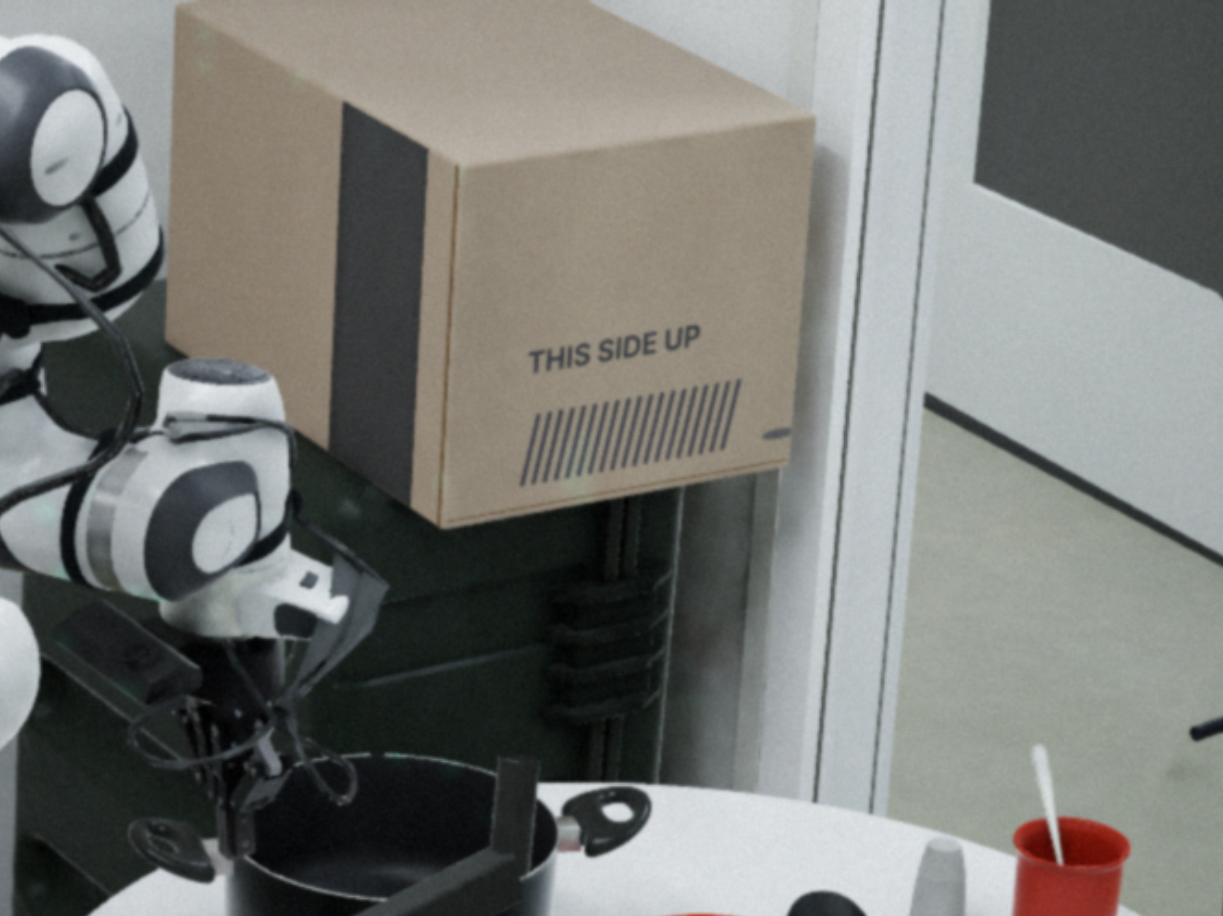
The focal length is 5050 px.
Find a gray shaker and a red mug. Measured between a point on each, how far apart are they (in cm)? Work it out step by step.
Gray shaker: at (937, 868), depth ≈ 374.8 cm
Red mug: at (1074, 905), depth ≈ 371.7 cm
Offset across the image ≈ 10.1 cm
Depth offset = 374.8 - 371.7 = 3.1 cm
Distance = sqrt(offset across the image^2 + depth offset^2) = sqrt(10.1^2 + 3.1^2) = 10.6 cm
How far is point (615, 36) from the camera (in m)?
4.15
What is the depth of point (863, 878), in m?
3.86
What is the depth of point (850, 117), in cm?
402.9
